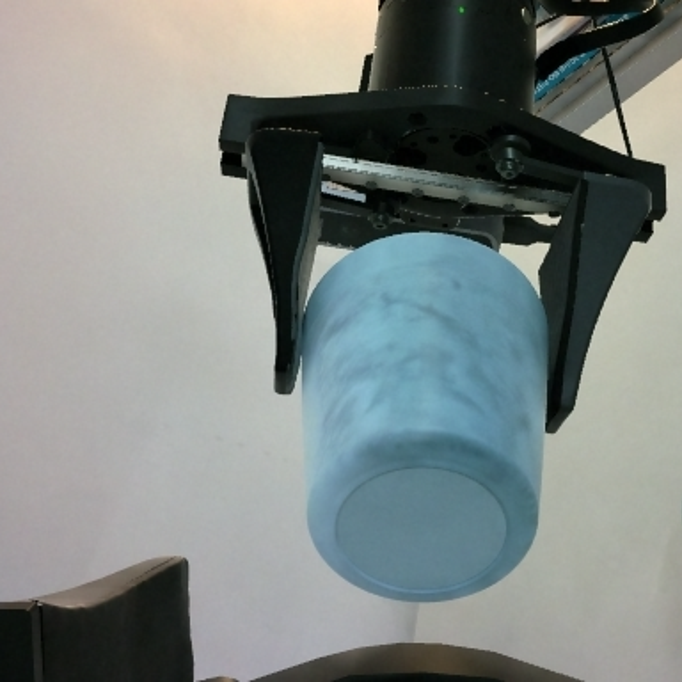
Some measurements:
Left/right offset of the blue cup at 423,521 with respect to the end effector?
Left: 0.3 centimetres.
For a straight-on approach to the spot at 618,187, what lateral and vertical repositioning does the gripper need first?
Right: 5.5 centimetres / up: 8.2 centimetres.
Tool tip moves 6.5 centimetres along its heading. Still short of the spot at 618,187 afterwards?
Yes.
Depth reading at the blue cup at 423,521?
About 24.3 centimetres.
